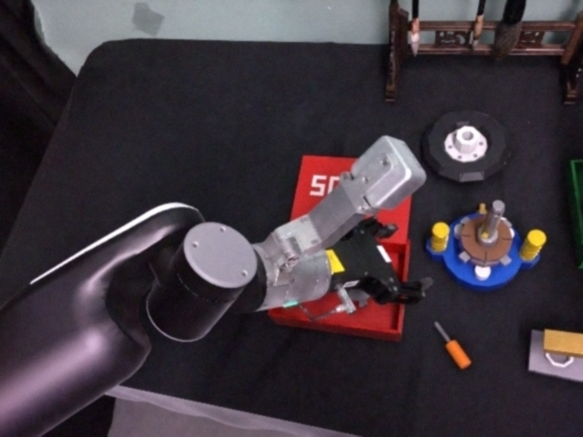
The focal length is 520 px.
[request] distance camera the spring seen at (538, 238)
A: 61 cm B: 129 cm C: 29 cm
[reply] A
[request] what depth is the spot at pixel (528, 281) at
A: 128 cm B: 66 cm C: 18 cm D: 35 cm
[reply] B
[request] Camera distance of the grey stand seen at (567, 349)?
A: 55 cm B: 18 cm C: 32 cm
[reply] A
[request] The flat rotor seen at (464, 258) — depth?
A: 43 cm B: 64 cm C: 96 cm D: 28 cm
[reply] B
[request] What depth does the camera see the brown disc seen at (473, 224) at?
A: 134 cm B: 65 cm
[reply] B
